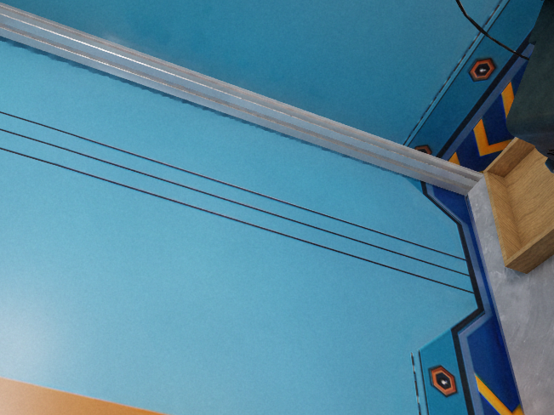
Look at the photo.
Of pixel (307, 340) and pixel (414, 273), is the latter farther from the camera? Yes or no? Yes
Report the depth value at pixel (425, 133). 995 mm
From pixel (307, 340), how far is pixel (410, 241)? 315 mm
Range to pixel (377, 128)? 995 mm
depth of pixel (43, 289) 597 mm
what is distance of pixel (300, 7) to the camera 845 mm
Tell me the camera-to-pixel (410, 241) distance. 900 mm
